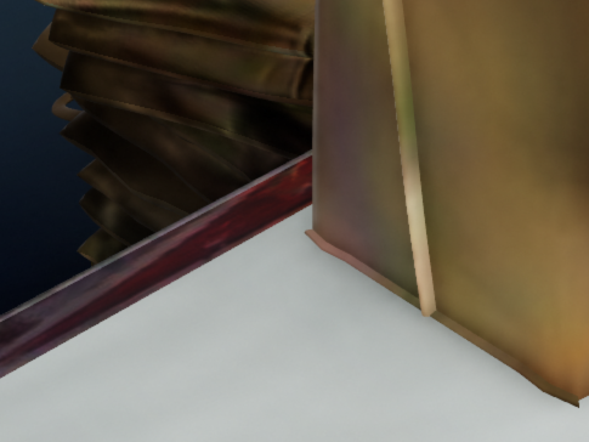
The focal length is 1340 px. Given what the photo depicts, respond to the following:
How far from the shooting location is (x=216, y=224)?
595 mm

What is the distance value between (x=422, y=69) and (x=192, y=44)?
1.651 feet

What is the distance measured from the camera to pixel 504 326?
0.507 meters

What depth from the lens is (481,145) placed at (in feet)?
1.507

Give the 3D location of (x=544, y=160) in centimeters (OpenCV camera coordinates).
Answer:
(8.2, -2.0, 44.8)

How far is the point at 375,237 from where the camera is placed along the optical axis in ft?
1.790

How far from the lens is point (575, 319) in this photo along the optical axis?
0.478 m

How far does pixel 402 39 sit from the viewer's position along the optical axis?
45.1 centimetres

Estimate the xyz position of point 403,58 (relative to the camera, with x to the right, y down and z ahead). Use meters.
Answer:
(0.037, -0.055, 0.456)

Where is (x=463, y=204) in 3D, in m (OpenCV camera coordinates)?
(0.060, -0.006, 0.484)

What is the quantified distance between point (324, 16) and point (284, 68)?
389mm

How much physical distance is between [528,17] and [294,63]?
47.8 cm

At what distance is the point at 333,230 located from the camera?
570mm

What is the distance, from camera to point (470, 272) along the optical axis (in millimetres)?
504

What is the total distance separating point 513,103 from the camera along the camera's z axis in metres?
0.441

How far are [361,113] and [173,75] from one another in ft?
1.485

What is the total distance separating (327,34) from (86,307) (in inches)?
5.99

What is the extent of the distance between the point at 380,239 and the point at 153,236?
0.354 feet
